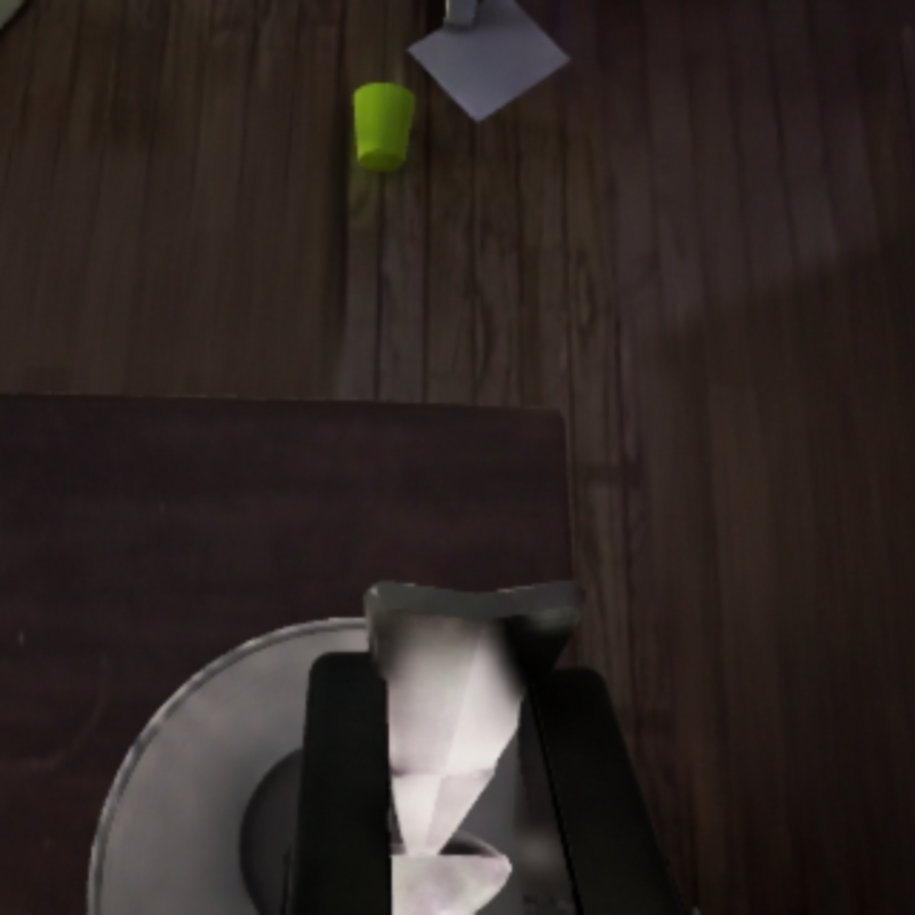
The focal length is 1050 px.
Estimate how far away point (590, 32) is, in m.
1.394
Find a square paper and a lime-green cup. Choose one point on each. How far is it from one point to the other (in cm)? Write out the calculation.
Square paper: pixel (516, 47), depth ≈ 138.0 cm
Lime-green cup: pixel (378, 118), depth ≈ 126.7 cm
Offset in the image plane ≈ 22.3 cm
Depth offset = 138.0 − 126.7 = 11.3 cm
Distance = √(offset in the image plane² + depth offset²) = √(22.3² + 11.3²) = 25.0 cm
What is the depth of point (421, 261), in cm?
128.3
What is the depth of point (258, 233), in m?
1.287
